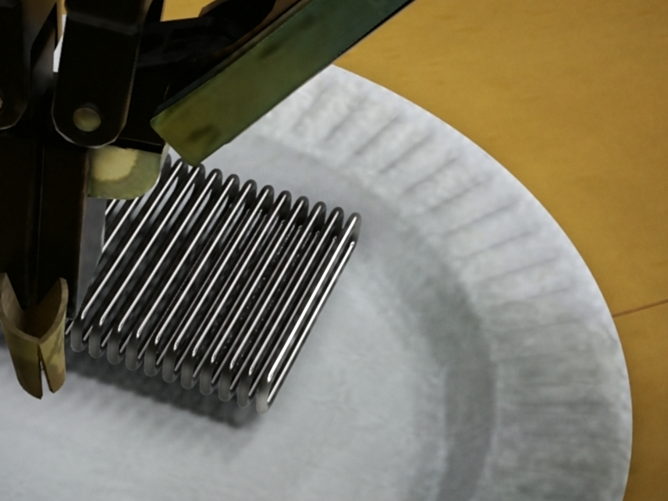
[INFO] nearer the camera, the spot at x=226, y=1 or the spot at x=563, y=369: spot at x=226, y=1
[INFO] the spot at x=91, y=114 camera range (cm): 36.1
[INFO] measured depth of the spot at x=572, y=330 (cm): 48.0
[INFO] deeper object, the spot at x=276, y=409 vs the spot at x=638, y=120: spot at x=638, y=120
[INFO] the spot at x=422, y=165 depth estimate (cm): 51.8
